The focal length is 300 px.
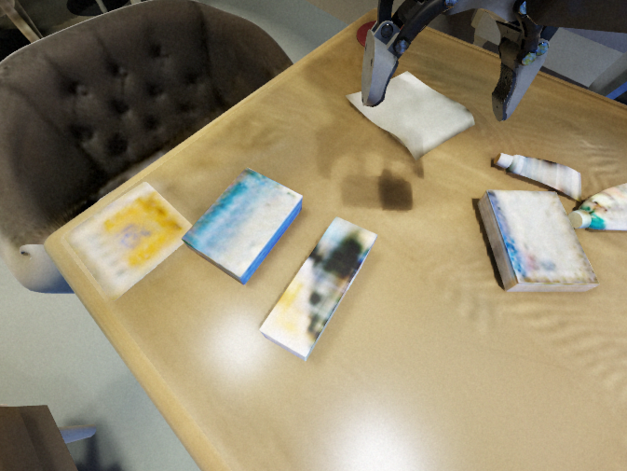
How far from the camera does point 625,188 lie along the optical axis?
342mm

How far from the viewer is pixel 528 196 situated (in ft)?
1.042

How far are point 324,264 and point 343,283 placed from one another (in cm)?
2.3

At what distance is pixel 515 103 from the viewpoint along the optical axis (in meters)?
0.221

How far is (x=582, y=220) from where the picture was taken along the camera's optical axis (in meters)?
0.313

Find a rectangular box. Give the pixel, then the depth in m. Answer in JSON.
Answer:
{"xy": [314, 302], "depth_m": 0.248}

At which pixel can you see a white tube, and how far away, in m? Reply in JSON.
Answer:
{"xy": [563, 177], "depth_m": 0.349}

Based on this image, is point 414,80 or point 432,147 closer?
point 432,147

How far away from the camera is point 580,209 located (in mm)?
320

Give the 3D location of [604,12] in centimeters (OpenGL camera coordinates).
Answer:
(9.7, 7.5, -10.2)

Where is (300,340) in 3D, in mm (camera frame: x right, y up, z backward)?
(-11, -81, -235)

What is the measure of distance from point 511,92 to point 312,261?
194mm

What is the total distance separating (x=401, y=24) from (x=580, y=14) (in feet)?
0.448

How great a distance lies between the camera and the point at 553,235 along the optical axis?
0.989 feet

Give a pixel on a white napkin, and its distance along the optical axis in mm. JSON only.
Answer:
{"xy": [407, 100], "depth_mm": 411}

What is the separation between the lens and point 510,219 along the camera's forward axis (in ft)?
1.001

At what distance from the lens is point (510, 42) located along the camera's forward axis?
0.208 metres

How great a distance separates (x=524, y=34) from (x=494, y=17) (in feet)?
0.078

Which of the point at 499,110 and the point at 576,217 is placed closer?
the point at 499,110

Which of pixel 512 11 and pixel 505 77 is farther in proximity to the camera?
pixel 505 77
